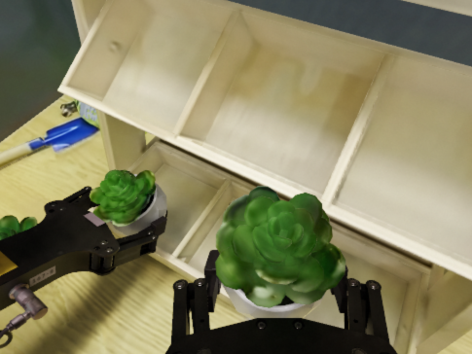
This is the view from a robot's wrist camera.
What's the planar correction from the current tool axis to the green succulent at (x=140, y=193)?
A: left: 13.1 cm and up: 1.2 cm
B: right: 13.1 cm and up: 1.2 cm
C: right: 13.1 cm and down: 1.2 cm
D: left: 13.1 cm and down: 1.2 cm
D
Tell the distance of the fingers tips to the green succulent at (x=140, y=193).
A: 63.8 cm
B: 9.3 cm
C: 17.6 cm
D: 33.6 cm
C
